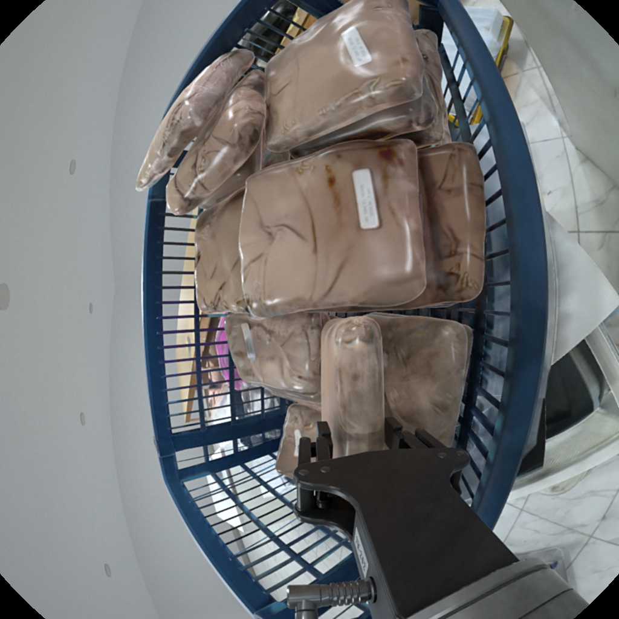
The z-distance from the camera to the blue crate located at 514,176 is 0.117 metres.
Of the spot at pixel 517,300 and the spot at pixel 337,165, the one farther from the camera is the spot at pixel 337,165.
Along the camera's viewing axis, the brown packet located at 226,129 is 0.179 metres out.
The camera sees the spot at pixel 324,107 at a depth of 0.157 metres.
